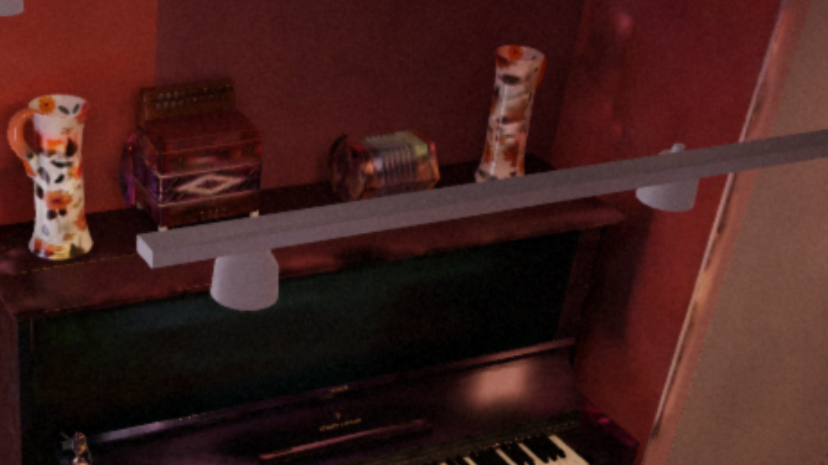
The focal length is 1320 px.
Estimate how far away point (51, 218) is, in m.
2.85
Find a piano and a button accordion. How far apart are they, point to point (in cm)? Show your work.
Piano: at (214, 456), depth ≈ 303.6 cm
Button accordion: at (196, 155), depth ≈ 294.7 cm
Gap across the image ≈ 68.1 cm
Depth gap = 303.6 - 294.7 = 8.9 cm
Distance = sqrt(gap across the image^2 + depth gap^2) = sqrt(68.1^2 + 8.9^2) = 68.7 cm
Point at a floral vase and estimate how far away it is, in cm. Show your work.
Location: (63, 218)
Edge pixels: (48, 95), (50, 258)
Apparent size = sqrt((50 - 48)^2 + (258 - 95)^2) = 163 px
Real size ≈ 34.9 cm
Depth = focal length * real size / apparent size = 1320 * 34.9 / 163 = 282.6 cm
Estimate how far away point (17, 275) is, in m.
2.81
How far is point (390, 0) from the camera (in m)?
3.17
